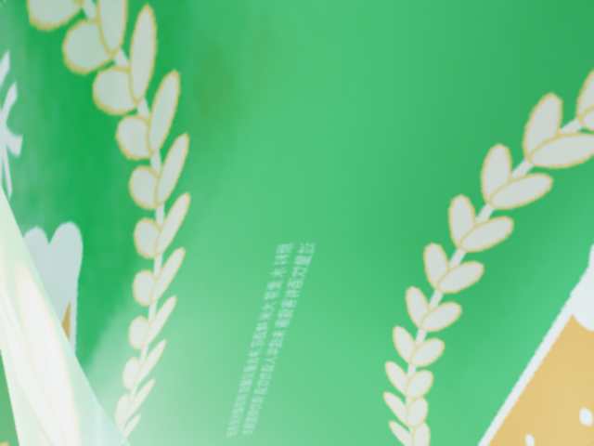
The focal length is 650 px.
What's the depth to the spot at pixel (326, 37)?
The z-distance from the camera to the spot at pixel (326, 37) is 7.0 cm.
Judge whether the spot at pixel (476, 185) lies more than 11 cm away from the camera.
no
Does the spot at pixel (530, 375) fall at a range of less than 16 cm from the camera?
yes
Looking at this photo, what's the depth of the spot at pixel (467, 107)?
In this image, the depth of the spot at pixel (467, 107) is roughly 7.7 cm.
is the spot at pixel (304, 38) closer than 5 cm to the camera
no
